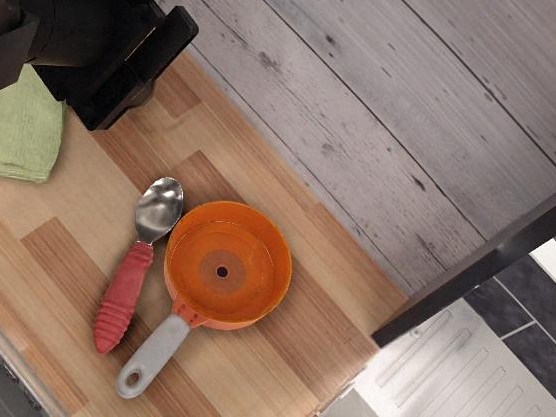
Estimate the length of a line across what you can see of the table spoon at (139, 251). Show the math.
Actual span ≈ 13.5 cm
Endpoints: (95, 345), (173, 179)
Span in the image = √((173 - 95)² + (345 - 179)²) = 183 px
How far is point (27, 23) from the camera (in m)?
0.416
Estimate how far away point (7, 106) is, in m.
0.608
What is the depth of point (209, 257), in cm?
60.7
